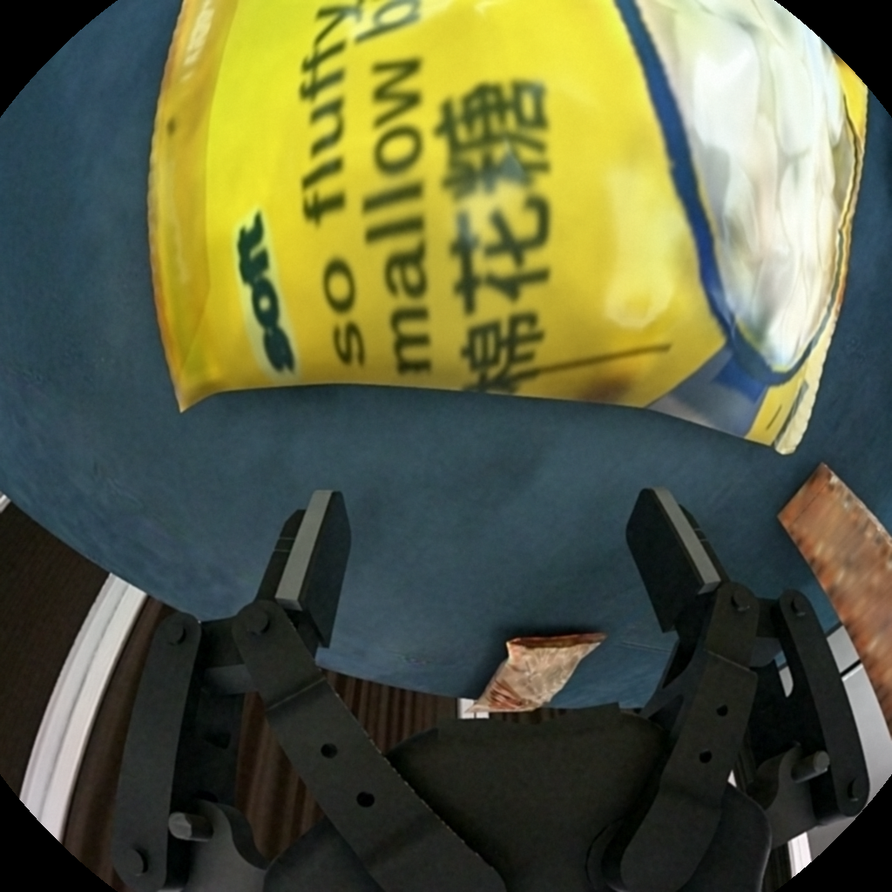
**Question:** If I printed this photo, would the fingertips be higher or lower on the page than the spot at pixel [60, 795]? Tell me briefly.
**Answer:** The fingertips are higher in the photo.

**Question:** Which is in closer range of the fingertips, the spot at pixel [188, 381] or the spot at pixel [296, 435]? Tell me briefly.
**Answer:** I'd say the spot at pixel [296, 435].

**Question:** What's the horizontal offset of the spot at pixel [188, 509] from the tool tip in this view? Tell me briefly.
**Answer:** 14.4 cm left, more or less.

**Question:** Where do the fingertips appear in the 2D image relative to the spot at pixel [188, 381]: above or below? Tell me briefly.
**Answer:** In the 2D image, the fingertips are below the spot at pixel [188, 381].

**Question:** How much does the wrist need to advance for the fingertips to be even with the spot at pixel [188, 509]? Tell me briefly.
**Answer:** It's 3.3 cm.

